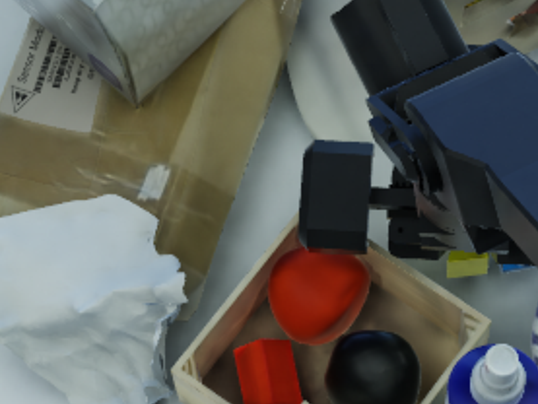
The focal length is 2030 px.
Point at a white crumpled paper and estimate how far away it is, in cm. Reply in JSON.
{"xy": [92, 292], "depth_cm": 116.8}
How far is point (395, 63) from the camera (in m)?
1.024
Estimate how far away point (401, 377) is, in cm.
116.7
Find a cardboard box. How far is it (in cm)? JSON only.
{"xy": [189, 160], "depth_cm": 120.4}
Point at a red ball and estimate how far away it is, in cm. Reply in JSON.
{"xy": [323, 311], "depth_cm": 118.0}
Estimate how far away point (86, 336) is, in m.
1.193
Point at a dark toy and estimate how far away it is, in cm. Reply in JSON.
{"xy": [360, 366], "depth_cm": 116.8}
